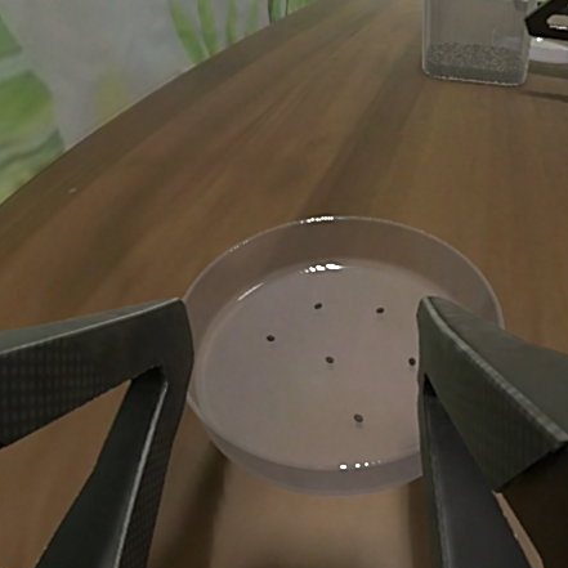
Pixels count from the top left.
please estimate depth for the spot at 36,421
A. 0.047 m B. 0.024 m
A. 0.047 m
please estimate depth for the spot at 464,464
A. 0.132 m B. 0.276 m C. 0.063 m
C. 0.063 m
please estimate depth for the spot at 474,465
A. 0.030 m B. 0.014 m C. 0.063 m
C. 0.063 m
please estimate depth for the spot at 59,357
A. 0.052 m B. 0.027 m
A. 0.052 m
